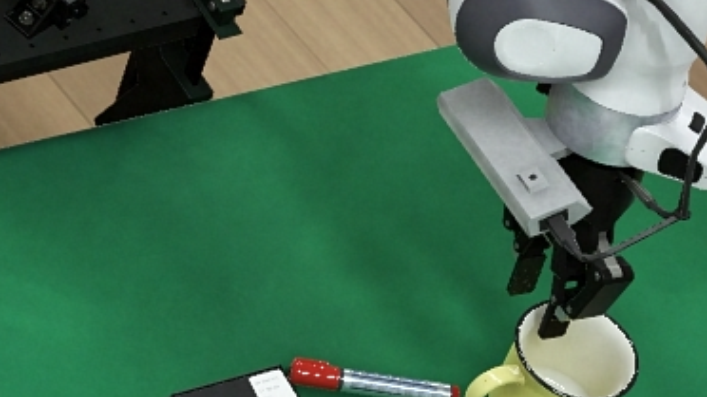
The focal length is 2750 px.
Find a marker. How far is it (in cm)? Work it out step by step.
Position in the image: (348, 382)
Opposite edges: (288, 369), (459, 396)
Span in pixels = sqrt((459 - 288)^2 + (396 - 369)^2) = 173 px
Real span ≈ 13.1 cm
Distance = focal length * real span / span in pixels = 2750 * 13.1 / 173 = 208.2 cm
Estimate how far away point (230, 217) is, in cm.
210.7
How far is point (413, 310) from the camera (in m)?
2.10
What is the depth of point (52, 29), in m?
2.13
